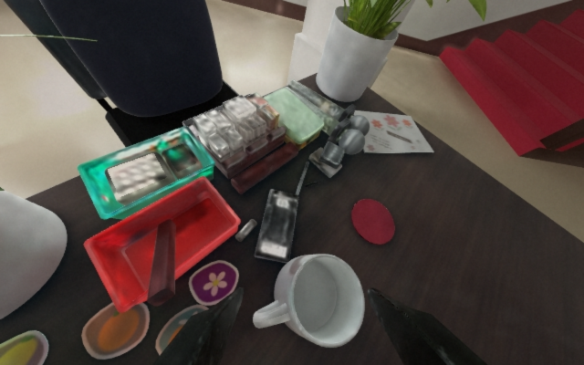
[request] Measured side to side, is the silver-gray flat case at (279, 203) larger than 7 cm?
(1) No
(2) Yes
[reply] 1
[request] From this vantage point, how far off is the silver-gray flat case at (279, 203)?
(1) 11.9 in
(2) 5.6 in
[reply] 1
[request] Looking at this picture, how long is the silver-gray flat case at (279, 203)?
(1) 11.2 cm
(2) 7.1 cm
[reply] 1
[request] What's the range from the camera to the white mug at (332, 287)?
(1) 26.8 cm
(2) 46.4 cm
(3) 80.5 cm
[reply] 1
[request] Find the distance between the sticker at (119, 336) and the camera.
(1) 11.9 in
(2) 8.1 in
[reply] 2
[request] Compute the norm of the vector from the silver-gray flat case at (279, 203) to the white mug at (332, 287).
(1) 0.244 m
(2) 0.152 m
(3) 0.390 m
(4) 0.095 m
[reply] 2
